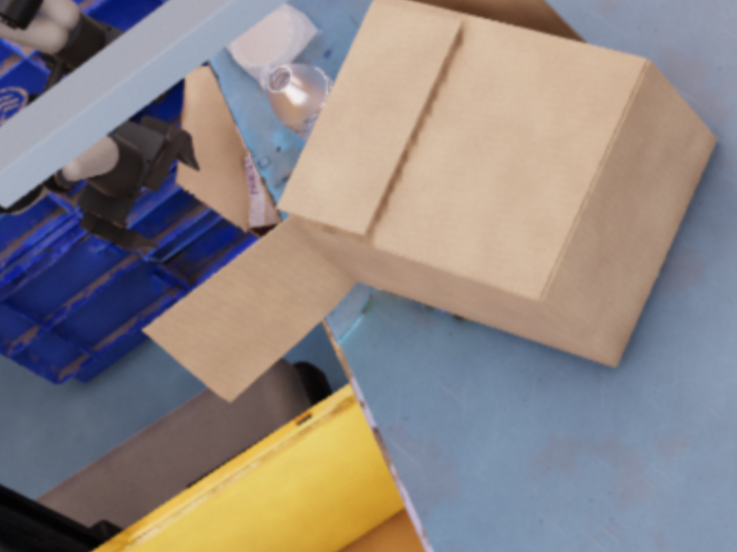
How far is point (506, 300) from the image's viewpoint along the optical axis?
2568mm

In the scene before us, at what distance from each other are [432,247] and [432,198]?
2.06 inches

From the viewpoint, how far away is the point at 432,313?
109.12 inches

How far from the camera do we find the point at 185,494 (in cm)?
297.3

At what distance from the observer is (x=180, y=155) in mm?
2792

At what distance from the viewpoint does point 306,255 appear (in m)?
2.746

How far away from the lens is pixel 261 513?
303.9 cm

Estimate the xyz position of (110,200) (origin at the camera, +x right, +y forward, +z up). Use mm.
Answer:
(-262, 2714, 77)

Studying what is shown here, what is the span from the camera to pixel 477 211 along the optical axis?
2.574 m

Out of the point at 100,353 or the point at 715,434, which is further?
the point at 100,353

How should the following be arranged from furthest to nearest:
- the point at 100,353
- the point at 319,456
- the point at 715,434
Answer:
1. the point at 100,353
2. the point at 319,456
3. the point at 715,434

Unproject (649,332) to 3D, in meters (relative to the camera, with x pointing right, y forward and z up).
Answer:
(0.275, 2.635, -0.055)

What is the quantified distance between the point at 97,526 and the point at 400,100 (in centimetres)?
110.5

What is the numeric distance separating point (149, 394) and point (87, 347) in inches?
4.55

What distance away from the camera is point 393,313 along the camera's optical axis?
2.797 m

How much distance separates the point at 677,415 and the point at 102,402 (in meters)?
1.576
